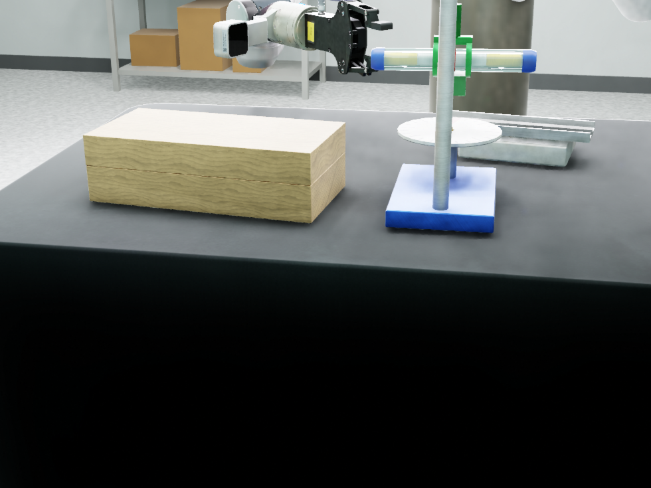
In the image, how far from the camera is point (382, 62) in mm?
1018

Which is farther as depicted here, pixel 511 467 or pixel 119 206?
pixel 119 206

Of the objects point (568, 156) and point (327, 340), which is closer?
point (327, 340)

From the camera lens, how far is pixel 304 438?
3.155 feet

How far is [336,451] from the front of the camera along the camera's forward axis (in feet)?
3.154

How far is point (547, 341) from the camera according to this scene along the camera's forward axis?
878mm

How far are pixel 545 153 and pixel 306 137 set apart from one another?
320mm

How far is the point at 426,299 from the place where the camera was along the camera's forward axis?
0.884 m

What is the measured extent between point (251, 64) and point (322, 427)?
584 mm

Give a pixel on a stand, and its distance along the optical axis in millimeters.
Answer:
[447,185], 954 millimeters

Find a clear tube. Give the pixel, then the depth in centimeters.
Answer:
(493,59), 100.0 centimeters

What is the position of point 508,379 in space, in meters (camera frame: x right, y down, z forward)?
(0.170, 0.126, 0.899)

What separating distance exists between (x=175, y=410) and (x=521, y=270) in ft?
1.231

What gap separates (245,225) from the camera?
0.986 meters

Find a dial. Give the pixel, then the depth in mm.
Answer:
(467, 131), 1038 mm

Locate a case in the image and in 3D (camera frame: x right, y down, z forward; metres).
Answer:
(279, 174), at (-0.046, -0.071, 0.976)

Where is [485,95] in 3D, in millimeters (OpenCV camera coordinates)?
(265, -245, 1589)

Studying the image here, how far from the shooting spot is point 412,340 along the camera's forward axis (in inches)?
35.50

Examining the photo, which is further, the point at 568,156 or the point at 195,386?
the point at 568,156

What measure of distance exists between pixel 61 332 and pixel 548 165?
0.599 metres

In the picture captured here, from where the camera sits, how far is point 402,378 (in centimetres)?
91.8
